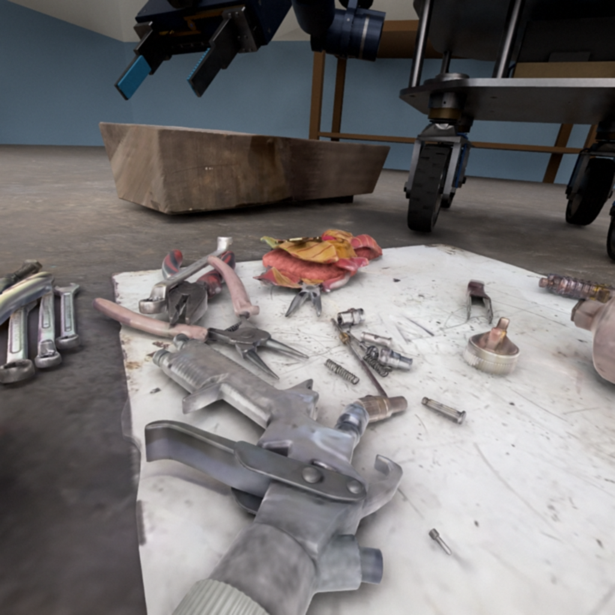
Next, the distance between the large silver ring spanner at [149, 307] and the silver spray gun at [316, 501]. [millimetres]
Between the large silver ring spanner at [149, 307] and the silver spray gun at [316, 501], the distance is 208 millimeters.

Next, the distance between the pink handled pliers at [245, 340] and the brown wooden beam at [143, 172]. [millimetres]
Between the pink handled pliers at [245, 340] and the brown wooden beam at [143, 172], the distance is 525 millimeters.

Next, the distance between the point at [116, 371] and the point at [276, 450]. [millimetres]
Between the point at [116, 371] and the point at [276, 450], the distance is 147 millimeters.

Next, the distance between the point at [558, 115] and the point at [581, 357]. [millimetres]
Between the point at [558, 115] and the point at [581, 357], the distance is 747 millimeters.

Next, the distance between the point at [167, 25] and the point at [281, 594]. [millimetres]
Between the point at [167, 25] and the point at [281, 594], the distance is 517 millimeters.

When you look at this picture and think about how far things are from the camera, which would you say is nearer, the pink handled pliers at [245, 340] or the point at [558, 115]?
The nearer to the camera, of the pink handled pliers at [245, 340] and the point at [558, 115], is the pink handled pliers at [245, 340].

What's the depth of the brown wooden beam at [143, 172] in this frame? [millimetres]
The range from the camera to the brown wooden beam at [143, 172] is 636 millimeters.

